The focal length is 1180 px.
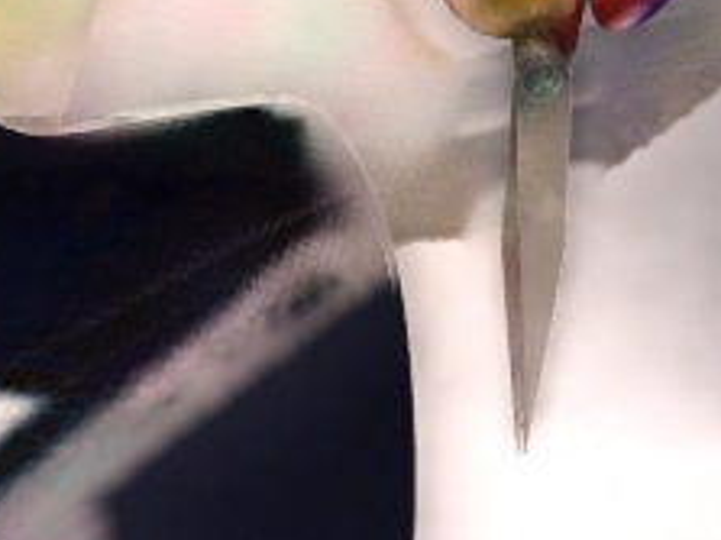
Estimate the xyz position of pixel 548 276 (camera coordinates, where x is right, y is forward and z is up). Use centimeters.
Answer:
(6.4, 43.6, -0.1)

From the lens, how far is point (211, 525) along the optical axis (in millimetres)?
398

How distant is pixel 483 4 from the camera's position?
0.427m

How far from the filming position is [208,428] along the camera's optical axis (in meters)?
0.400

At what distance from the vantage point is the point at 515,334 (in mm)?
442

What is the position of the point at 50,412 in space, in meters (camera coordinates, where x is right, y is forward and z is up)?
(-0.107, 0.402, -0.049)

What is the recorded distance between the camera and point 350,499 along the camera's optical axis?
411mm

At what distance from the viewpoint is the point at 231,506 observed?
0.399m

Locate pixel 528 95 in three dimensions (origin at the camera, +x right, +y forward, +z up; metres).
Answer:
(0.059, 0.433, 0.063)

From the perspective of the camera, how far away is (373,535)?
1.361 feet

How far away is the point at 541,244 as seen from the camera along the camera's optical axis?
1.429 ft

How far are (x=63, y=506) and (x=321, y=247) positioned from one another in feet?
0.408

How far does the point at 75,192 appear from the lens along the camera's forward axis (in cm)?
42.3

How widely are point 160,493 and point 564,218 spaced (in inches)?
6.70
